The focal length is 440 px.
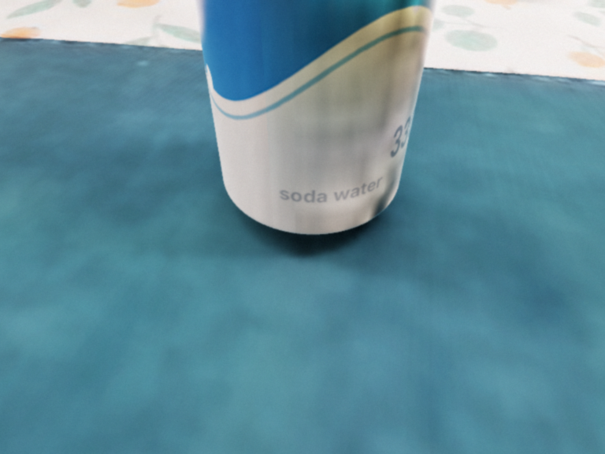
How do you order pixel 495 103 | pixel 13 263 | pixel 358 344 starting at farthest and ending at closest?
pixel 495 103
pixel 13 263
pixel 358 344

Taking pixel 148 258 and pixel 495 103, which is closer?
pixel 148 258

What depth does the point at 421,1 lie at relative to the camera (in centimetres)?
10.0

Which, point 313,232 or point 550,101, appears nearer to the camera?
point 313,232

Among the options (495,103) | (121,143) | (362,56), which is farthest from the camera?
(495,103)

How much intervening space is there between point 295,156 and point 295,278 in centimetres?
4.3

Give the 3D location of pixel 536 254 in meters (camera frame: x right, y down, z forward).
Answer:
(0.081, 0.010, 0.151)

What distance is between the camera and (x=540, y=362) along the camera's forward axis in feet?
0.406

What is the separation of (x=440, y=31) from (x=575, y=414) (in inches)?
9.40

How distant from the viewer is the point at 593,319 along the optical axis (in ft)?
0.437

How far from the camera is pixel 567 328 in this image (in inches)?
5.17

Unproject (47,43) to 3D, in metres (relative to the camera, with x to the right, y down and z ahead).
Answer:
(-0.150, -0.108, 0.264)

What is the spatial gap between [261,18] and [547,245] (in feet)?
0.405

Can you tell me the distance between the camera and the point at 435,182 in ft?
0.583

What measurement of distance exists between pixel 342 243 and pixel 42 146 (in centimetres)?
13.8

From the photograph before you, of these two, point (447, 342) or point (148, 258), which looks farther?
point (148, 258)

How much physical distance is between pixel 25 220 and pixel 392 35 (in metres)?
0.142

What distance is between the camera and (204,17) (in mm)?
109

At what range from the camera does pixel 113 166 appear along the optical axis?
0.184 meters

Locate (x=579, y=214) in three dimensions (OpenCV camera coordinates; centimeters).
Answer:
(10.5, -0.5, 16.5)

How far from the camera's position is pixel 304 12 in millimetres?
93

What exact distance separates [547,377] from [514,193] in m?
0.078

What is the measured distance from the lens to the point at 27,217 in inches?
6.43
